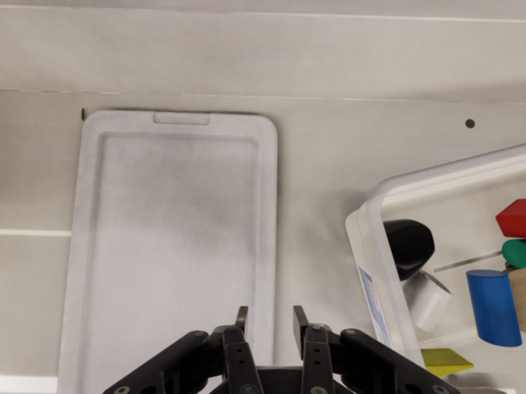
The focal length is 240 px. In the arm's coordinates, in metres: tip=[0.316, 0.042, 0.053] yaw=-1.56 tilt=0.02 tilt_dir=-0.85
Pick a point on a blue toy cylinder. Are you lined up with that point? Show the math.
Blue toy cylinder: pixel (501, 310)
Where the gripper would land: (269, 296)
Gap right in the picture ≈ 0.209 m
Gap up in the picture ≈ -0.005 m
Picture right, in the arm's axes = (cos(yaw), sin(yaw)) = (cos(-1.56), sin(-1.56)) = (0.011, -1.000)
Picture up, in the arm's axes = (-sin(yaw), cos(yaw)) = (1.000, 0.011)
Move = gap right × picture right + gap up × picture up = 0.209 × (0.011, -1.000) + (-0.005) × (1.000, 0.011) = (-0.003, -0.209) m
Target = tip + move = (0.316, 0.042) + (-0.003, -0.209) = (0.313, -0.167) m
Distance to move = √((-0.003)² + (-0.209)²) = 0.209 m
Lined up (within 0.02 m)? 0.209 ≥ 0.02, so no
